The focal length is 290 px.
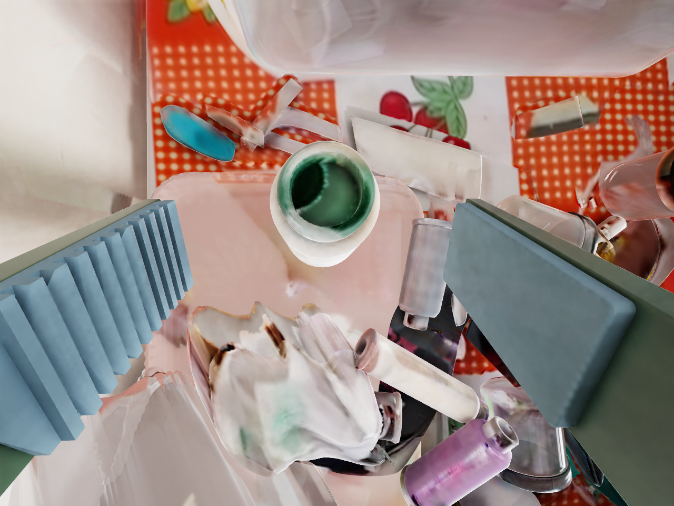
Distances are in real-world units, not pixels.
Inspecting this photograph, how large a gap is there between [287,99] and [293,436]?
7.74 inches

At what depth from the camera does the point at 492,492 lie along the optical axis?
0.564 feet

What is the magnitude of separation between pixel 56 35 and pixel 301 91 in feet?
0.389

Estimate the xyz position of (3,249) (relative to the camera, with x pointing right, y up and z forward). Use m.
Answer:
(-0.125, 0.001, 0.111)

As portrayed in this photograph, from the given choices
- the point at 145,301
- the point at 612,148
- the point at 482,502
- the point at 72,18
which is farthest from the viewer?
the point at 612,148

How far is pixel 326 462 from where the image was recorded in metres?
0.172

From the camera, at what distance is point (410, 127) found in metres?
0.192

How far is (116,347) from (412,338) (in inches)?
6.19

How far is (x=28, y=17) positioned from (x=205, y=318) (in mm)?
152

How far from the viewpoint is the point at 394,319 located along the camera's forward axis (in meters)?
0.179

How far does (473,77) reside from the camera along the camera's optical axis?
0.641 ft

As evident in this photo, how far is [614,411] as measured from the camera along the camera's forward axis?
0.125ft

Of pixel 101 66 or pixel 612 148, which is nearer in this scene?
pixel 101 66

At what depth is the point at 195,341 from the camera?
16.5 centimetres

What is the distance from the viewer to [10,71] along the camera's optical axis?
0.374ft

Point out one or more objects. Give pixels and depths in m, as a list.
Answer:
- white thread spool (390, 369): 0.154 m
- purple cylinder (461, 464): 0.150 m
- grey cylinder (418, 290): 0.166 m
- small crumpled bag (313, 389): 0.153 m

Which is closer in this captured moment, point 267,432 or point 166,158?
point 267,432

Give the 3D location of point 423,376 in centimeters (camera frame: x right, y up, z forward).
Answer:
(4.6, -6.6, 15.7)
